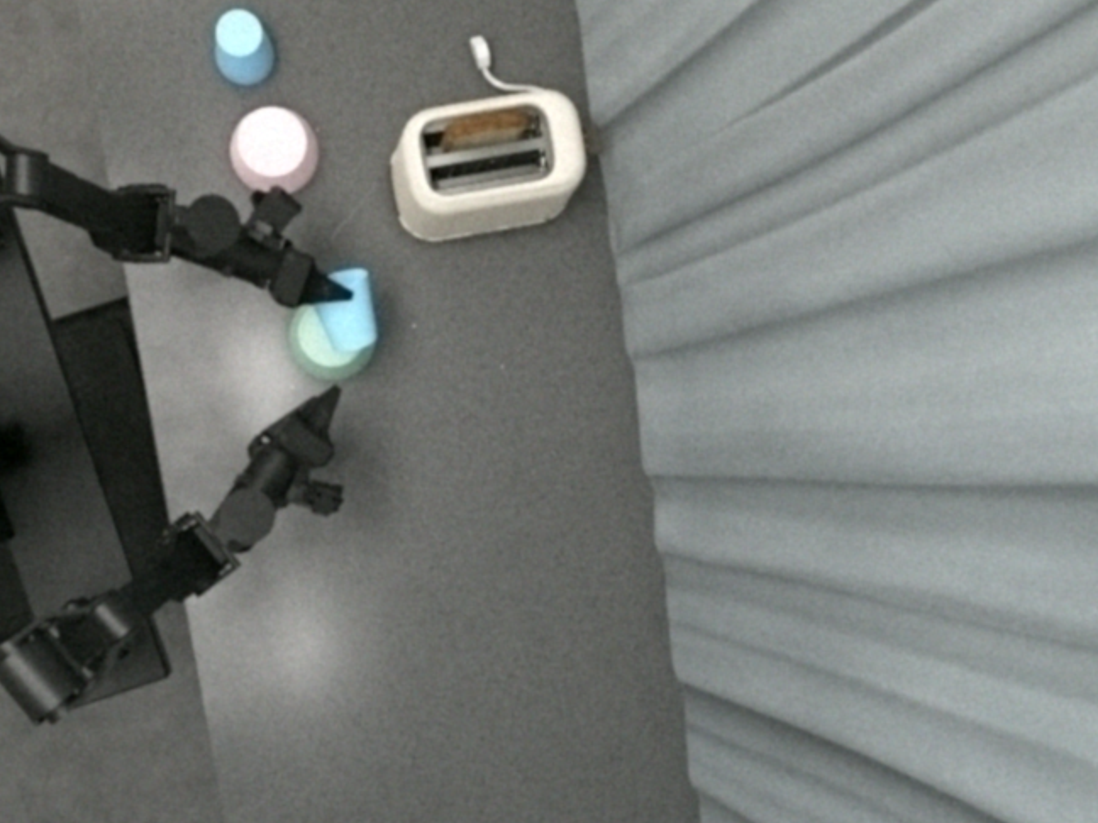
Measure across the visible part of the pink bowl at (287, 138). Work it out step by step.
Actual span ~ 11.3 cm
Edges: (230, 145), (318, 152)
Span in pixels = sqrt((318 - 230)**2 + (152 - 145)**2) = 88 px
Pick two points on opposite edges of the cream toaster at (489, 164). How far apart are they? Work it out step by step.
Actual span ~ 27.3 cm
Edges: (390, 181), (601, 146)
Span in pixels = sqrt((601 - 390)**2 + (181 - 146)**2) = 214 px
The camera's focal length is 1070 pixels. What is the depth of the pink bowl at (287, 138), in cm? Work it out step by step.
Distance from the camera = focal length * actual span / span in pixels = 1070 * 11.3 / 88 = 137.4 cm
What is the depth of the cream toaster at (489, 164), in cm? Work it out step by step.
Distance from the camera = focal length * actual span / span in pixels = 1070 * 27.3 / 214 = 136.5 cm
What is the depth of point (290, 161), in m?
1.374
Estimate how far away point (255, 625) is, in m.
1.445
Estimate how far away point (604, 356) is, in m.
1.466
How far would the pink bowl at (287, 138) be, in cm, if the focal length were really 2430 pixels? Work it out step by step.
Distance from the camera = focal length * actual span / span in pixels = 2430 * 11.3 / 88 = 312.0 cm
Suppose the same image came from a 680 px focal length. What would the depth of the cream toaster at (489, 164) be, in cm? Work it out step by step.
Distance from the camera = focal length * actual span / span in pixels = 680 * 27.3 / 214 = 86.7 cm
